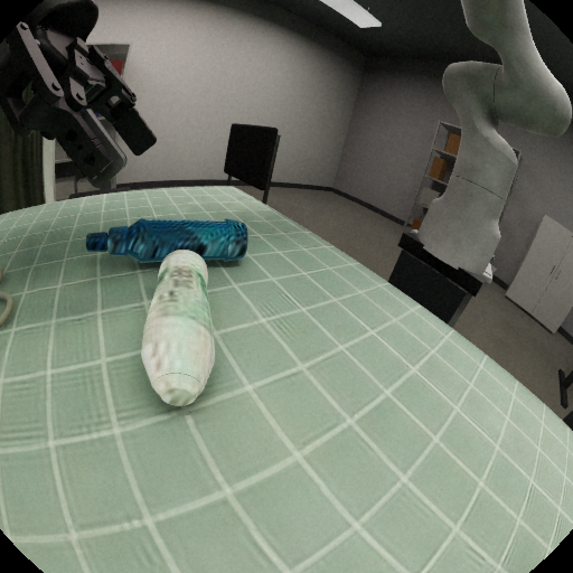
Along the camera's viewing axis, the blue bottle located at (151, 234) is 7.8 inches out.
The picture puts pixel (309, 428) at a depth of 4.9 inches.
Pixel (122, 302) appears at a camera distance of 6.7 inches.
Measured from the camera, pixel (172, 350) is 4.1 inches away.
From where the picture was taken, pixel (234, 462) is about 4.0 inches away.
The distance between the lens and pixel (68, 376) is 4.2 inches.
